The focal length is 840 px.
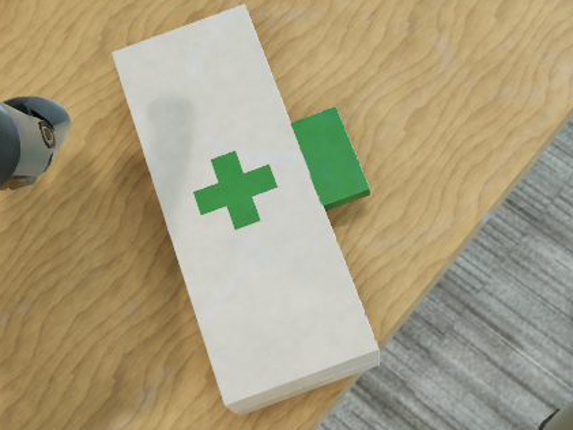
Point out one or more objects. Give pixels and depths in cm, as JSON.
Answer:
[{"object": "white case", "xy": [234, 206], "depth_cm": 30.6}]

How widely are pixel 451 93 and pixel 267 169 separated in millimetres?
89

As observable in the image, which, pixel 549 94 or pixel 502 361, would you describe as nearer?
pixel 549 94

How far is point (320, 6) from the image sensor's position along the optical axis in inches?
14.44

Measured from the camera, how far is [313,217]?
301mm

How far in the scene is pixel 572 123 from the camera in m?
1.164

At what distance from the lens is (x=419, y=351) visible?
1.075 metres

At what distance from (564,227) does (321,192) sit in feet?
2.902

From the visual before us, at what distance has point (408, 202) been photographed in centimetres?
33.1

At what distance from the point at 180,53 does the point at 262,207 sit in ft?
0.241

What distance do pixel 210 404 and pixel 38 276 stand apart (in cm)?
8.9

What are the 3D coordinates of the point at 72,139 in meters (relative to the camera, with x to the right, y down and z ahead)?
(-0.091, -0.032, 0.358)

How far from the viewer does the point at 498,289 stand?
1.093 metres

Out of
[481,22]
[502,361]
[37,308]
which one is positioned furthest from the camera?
[502,361]

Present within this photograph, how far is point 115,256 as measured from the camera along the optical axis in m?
0.337

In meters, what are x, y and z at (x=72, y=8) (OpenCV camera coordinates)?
(-0.095, -0.092, 0.381)

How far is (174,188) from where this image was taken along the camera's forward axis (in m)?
0.311
